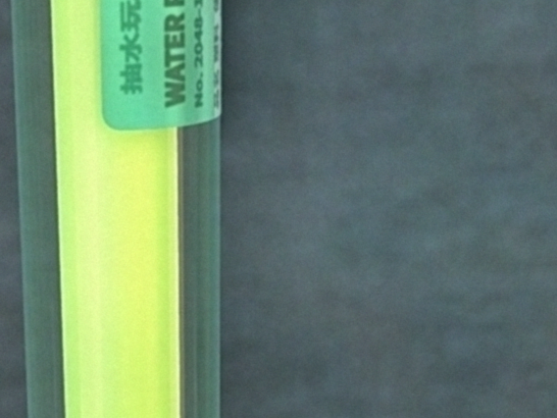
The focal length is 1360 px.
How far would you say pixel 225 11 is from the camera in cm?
20.2

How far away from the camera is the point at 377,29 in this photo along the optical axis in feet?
0.670

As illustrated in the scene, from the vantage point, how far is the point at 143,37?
17.2 cm

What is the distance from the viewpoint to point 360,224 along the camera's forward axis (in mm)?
211

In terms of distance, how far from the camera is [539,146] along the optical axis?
0.690ft

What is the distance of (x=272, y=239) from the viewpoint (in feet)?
0.691

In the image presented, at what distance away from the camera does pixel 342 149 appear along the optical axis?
208 mm

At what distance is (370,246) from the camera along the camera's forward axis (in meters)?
0.212

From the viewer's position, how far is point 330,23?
20.3 centimetres
